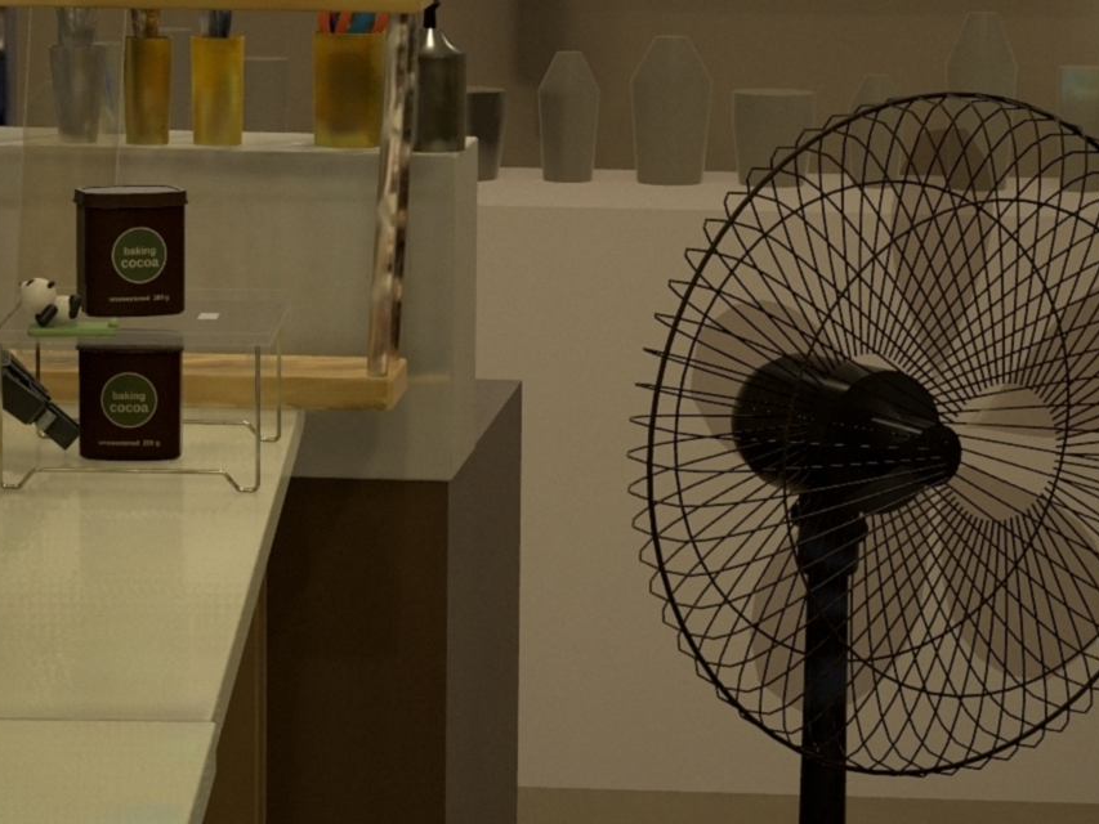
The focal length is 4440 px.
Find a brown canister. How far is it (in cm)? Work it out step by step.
Location: (124, 259)
Opposite edges: (76, 260), (185, 260)
Apparent size = 185 − 76 = 109 px
Real size ≈ 9.8 cm
Distance = focal length × real size ÷ apparent size = 4440 × 9.8 ÷ 109 = 399.2 cm
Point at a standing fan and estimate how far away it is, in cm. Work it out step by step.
Location: (875, 565)
Opposite edges: (912, 95), (912, 776)
Apparent size = 776 − 95 = 681 px
Real size ≈ 63.4 cm
Distance = focal length × real size ÷ apparent size = 4440 × 63.4 ÷ 681 = 413.4 cm
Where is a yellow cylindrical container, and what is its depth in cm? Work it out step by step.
Location: (222, 126)
Opposite edges: (217, 38), (217, 145)
Apparent size = 145 − 38 = 107 px
Real size ≈ 10.9 cm
Distance = focal length × real size ÷ apparent size = 4440 × 10.9 ÷ 107 = 452.3 cm
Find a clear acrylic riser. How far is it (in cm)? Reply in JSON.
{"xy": [264, 316], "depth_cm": 399.9}
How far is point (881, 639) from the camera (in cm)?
405.7
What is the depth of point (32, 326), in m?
3.859
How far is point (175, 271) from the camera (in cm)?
399.0
